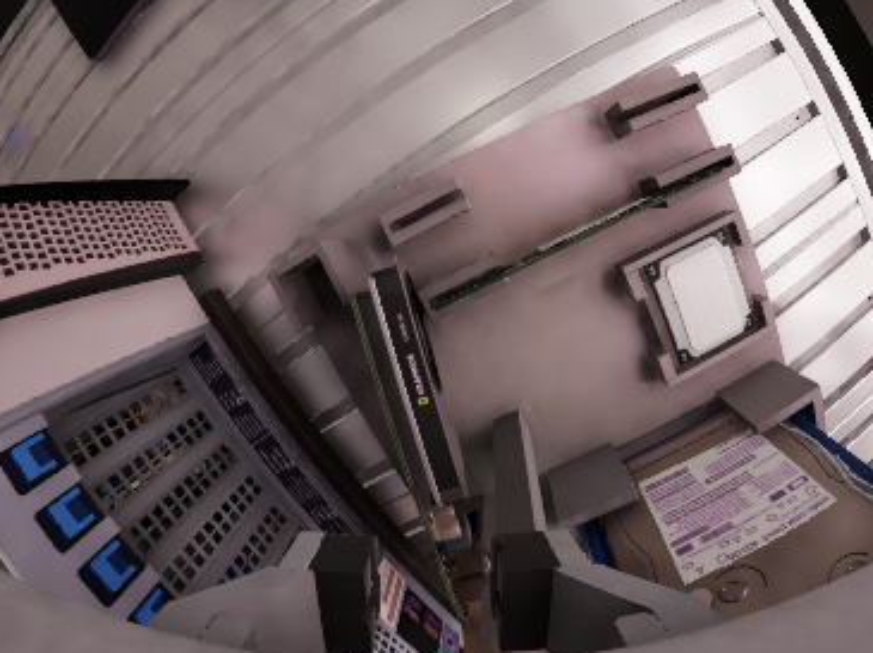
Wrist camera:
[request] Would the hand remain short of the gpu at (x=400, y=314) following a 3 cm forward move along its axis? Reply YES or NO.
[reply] YES.
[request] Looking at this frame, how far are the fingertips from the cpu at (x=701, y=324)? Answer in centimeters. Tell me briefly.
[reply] approx 16.9 cm
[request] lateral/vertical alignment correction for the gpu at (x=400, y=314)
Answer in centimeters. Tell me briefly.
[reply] Adjust 1.1 cm left and 5.1 cm up.
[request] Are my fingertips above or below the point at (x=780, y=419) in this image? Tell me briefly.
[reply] In the image, the fingertips are below the point at (x=780, y=419).
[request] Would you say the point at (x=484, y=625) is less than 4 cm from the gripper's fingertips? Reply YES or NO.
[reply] YES.
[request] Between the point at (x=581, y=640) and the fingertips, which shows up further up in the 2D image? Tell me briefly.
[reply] The fingertips are further up in the 2D image.
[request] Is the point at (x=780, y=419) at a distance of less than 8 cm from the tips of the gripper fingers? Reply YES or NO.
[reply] NO.
